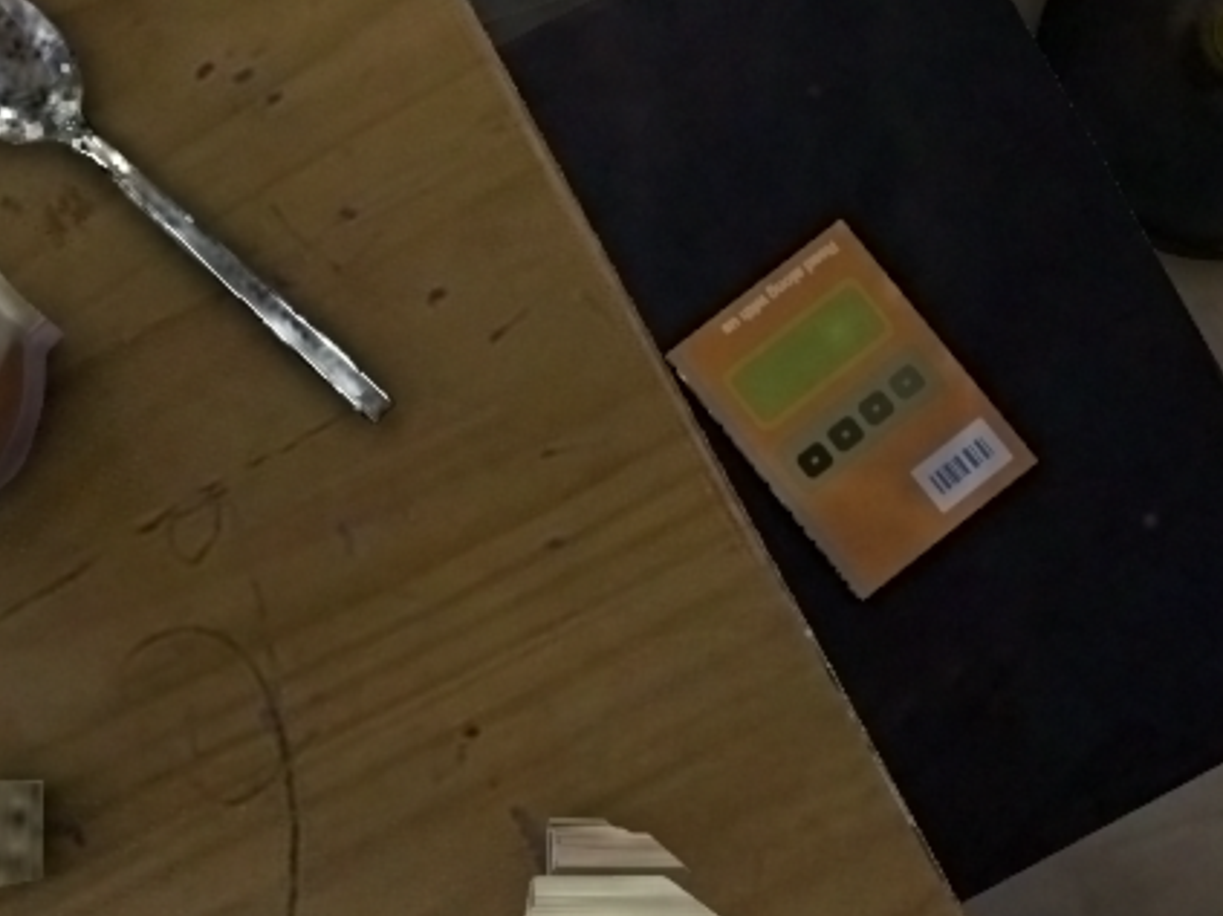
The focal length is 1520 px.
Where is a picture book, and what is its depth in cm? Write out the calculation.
Location: (822, 400)
Edge pixels: (753, 286), (949, 531)
Size in the image = sqrt((949 - 753)**2 + (531 - 286)**2) = 314 px
Actual size ~ 19.4 cm
Distance = focal length * actual size / size in the image = 1520 * 19.4 / 314 = 93.9 cm
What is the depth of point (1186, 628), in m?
0.93
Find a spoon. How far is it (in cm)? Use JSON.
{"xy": [36, 85], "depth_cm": 40.5}
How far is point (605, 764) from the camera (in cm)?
39.2
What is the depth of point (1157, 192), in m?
1.33
